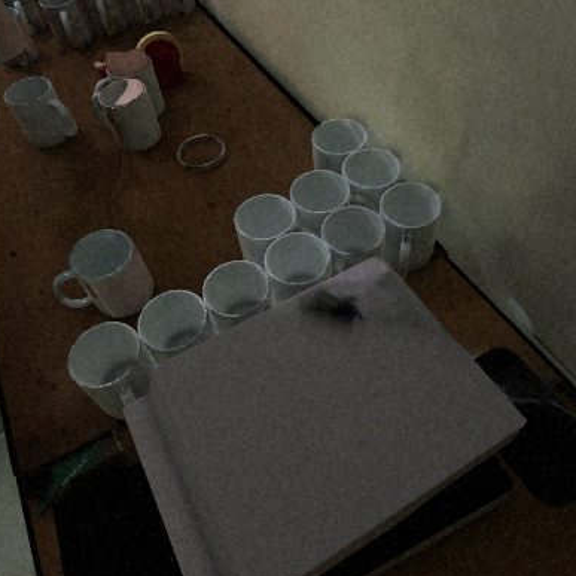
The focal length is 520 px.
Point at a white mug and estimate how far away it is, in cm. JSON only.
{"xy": [34, 109], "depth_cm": 91.0}
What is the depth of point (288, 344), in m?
0.506
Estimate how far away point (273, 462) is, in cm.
43.7
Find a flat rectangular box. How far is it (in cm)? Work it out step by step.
Location: (264, 477)
Opposite edges: (190, 502), (446, 327)
Span in the image = sqrt((446 - 190)**2 + (502 - 327)**2) = 310 px
Actual span ~ 28.1 cm
Depth = focal length * actual span / span in the image = 520 * 28.1 / 310 = 47.1 cm
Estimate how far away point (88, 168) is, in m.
0.927
